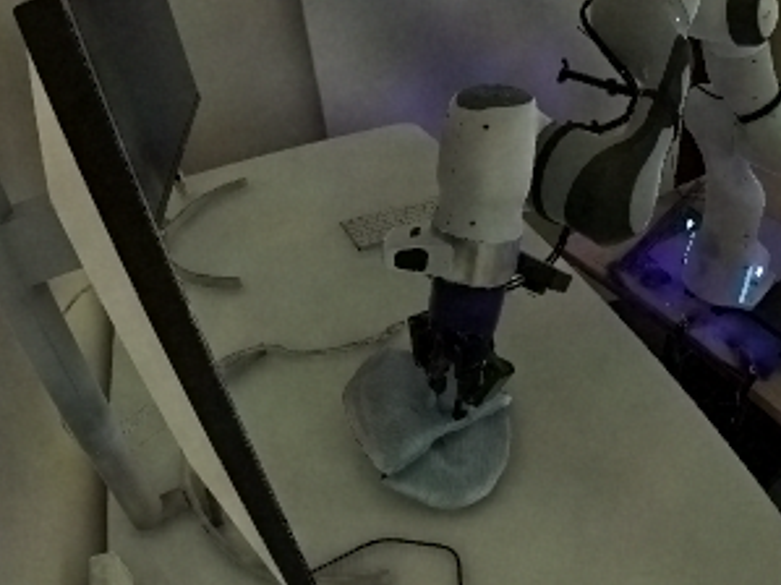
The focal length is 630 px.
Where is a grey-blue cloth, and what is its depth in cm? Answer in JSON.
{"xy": [385, 398], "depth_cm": 69.7}
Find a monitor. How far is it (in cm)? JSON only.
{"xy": [113, 231], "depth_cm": 18.4}
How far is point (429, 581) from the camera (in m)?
0.594
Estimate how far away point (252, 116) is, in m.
1.571
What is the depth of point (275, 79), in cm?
151.7
